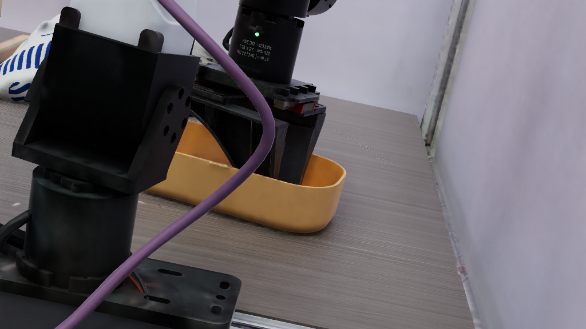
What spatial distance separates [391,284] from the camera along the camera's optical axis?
696mm

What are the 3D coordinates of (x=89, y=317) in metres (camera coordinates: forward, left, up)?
(0.513, 0.114, -0.086)

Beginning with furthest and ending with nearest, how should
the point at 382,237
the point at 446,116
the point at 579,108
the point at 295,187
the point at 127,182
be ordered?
the point at 446,116 → the point at 382,237 → the point at 295,187 → the point at 579,108 → the point at 127,182

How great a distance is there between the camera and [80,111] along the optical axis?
51.3 centimetres

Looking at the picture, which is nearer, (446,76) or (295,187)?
(295,187)

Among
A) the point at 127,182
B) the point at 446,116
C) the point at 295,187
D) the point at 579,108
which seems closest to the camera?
the point at 127,182

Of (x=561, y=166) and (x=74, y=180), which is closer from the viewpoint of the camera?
(x=74, y=180)

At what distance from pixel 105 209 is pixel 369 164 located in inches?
20.31

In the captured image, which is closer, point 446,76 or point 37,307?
point 37,307

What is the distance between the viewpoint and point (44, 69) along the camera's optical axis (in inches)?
21.08

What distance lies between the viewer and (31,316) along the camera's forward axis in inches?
19.75

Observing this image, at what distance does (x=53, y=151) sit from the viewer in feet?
1.714

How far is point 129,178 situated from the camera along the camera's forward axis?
50.3 cm

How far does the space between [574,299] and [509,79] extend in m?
0.372

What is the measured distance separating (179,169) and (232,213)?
57 mm

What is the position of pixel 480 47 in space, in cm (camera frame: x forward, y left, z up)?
(111.8, -23.1, 14.4)

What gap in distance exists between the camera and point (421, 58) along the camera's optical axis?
129.4 centimetres

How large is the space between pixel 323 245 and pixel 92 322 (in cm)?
27.2

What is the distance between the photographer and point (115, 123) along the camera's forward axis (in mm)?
507

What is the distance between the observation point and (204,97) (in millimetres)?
735

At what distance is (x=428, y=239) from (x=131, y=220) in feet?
1.139

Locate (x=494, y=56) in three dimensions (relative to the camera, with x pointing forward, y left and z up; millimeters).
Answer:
(1025, -227, 121)

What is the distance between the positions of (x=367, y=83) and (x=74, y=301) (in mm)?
845
